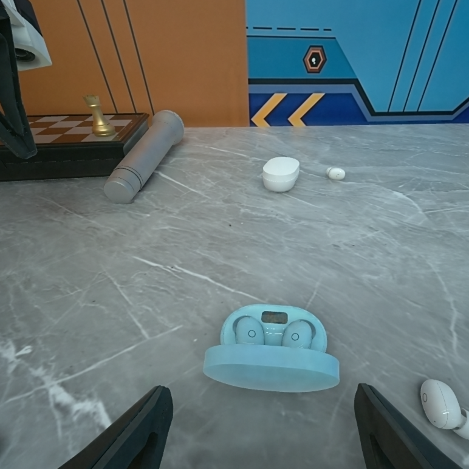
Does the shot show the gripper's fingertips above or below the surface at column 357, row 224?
below
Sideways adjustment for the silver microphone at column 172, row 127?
left 15.0 centimetres
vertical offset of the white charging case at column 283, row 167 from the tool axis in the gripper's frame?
up 7.9 centimetres
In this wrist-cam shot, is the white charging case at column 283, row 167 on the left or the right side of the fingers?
right
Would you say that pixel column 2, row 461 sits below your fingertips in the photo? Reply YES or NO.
YES
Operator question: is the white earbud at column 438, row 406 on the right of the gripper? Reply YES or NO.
YES
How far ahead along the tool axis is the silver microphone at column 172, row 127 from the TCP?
37.2 centimetres
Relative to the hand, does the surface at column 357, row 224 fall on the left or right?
right
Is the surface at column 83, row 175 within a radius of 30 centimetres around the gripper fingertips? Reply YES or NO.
NO
